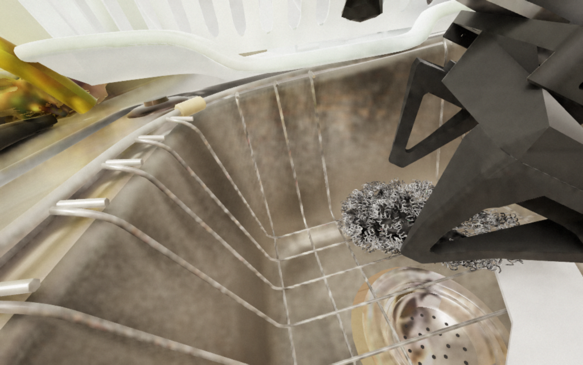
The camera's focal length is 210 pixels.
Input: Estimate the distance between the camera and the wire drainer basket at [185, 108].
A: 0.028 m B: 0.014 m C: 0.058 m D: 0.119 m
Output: D
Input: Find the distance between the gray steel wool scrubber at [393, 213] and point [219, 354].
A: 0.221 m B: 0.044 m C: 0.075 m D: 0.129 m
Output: D
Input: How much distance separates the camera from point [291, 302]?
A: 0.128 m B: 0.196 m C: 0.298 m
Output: B
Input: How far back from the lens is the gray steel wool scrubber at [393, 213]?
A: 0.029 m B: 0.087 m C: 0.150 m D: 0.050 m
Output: C
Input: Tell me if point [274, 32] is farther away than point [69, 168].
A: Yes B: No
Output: A
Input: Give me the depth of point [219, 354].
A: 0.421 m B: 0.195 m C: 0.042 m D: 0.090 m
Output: D
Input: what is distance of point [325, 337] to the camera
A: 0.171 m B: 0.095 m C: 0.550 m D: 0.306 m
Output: A
